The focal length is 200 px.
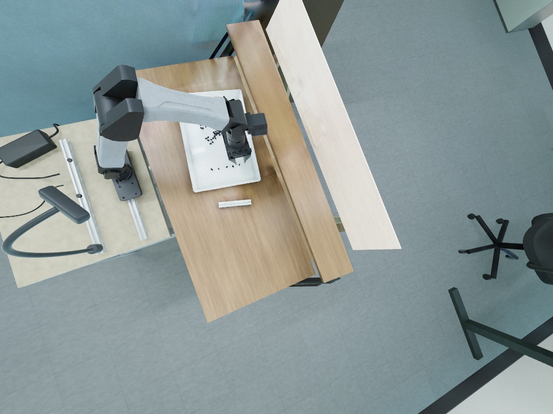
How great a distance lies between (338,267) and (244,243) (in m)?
0.363

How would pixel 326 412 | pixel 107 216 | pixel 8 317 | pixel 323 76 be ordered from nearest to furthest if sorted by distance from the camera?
pixel 323 76, pixel 107 216, pixel 8 317, pixel 326 412

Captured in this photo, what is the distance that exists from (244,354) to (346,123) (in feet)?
5.309

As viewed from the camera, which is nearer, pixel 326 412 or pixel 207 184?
pixel 207 184

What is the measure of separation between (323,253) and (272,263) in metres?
0.205

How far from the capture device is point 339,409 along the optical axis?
1.528 m

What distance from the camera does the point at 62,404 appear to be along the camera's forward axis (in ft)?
3.943

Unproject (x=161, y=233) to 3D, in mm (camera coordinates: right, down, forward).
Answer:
(-431, 98, 744)

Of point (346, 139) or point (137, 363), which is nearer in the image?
point (346, 139)

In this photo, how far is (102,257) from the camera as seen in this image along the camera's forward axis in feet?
2.294

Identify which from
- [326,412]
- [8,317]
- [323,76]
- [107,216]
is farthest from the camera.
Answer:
[326,412]

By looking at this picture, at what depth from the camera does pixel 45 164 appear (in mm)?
693

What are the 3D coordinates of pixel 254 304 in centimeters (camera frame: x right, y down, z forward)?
(-16.6, 72.8, 148.0)

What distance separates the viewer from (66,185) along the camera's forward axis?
699 millimetres

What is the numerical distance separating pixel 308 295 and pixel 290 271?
899mm

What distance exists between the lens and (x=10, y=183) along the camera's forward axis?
668mm

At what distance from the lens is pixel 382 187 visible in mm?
1804

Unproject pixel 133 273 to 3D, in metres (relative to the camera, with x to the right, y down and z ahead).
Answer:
(-0.963, 0.450, 1.344)

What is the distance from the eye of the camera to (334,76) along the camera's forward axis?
1819mm

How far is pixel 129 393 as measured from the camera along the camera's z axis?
1273 mm

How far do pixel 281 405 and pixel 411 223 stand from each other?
5.914 feet

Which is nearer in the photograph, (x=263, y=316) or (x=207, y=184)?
(x=207, y=184)

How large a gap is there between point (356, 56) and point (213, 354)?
2.782 meters
